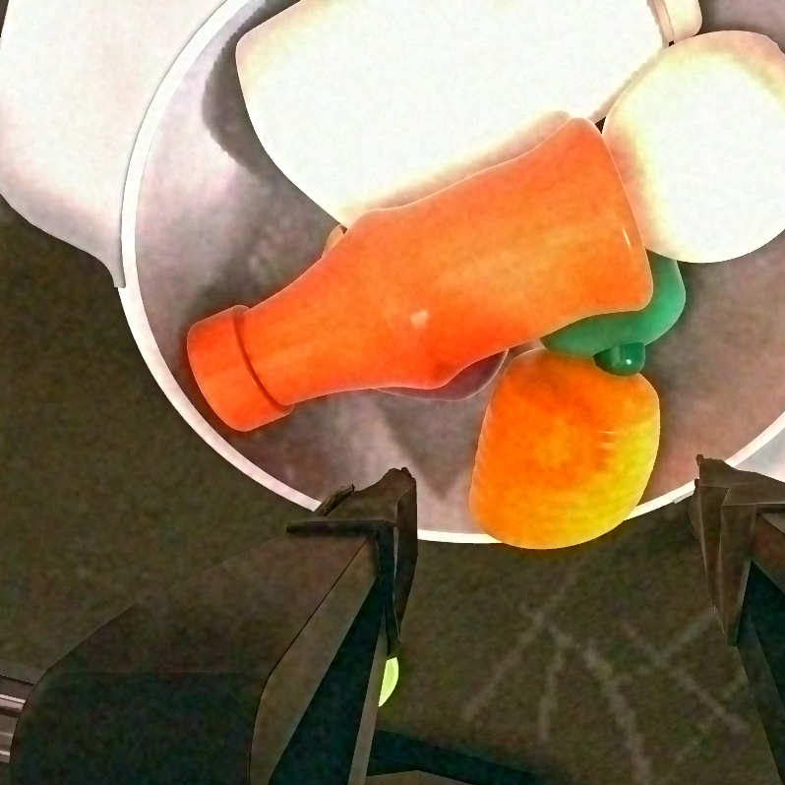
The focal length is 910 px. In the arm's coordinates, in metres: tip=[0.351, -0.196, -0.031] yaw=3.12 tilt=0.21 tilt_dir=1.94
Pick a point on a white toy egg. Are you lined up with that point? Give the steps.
White toy egg: at (700, 112)
Spot straight below the gripper: (506, 244)
Error right in the picture ≈ 0.027 m
Error up in the picture ≈ 0.046 m
Picture right, in the arm's axes = (cos(yaw), sin(yaw)) = (cos(3.12), sin(3.12)) = (-1.000, 0.022)
Picture up, in the arm's axes = (-sin(yaw), cos(yaw)) = (-0.022, -1.000)
Move = error right * picture right + error up * picture up = 0.027 * (-1.000, 0.022) + 0.046 * (-0.022, -1.000) = (-0.028, -0.045) m
Goal = tip + move = (0.351, -0.196) + (-0.028, -0.045) = (0.323, -0.241) m
Distance to move = sqrt((-0.028)^2 + (-0.045)^2) = 0.053 m
Lined up (within 0.02 m)? 0.053 >= 0.02, so no
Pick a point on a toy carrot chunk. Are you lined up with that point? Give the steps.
Toy carrot chunk: at (573, 482)
Spot straight below the gripper: (506, 244)
Error right in the picture ≈ 0.006 m
Error up in the picture ≈ -0.012 m
Picture right, in the arm's axes = (cos(yaw), sin(yaw)) = (cos(3.12), sin(3.12)) = (-1.000, 0.022)
Picture up, in the arm's axes = (-sin(yaw), cos(yaw)) = (-0.022, -1.000)
Move = error right * picture right + error up * picture up = 0.006 * (-1.000, 0.022) + (-0.012) * (-0.022, -1.000) = (-0.006, 0.012) m
Goal = tip + move = (0.351, -0.196) + (-0.006, 0.012) = (0.345, -0.184) m
Distance to move = sqrt((-0.006)^2 + 0.012^2) = 0.013 m
Lined up (within 0.02 m)? 0.013 < 0.02, so yes
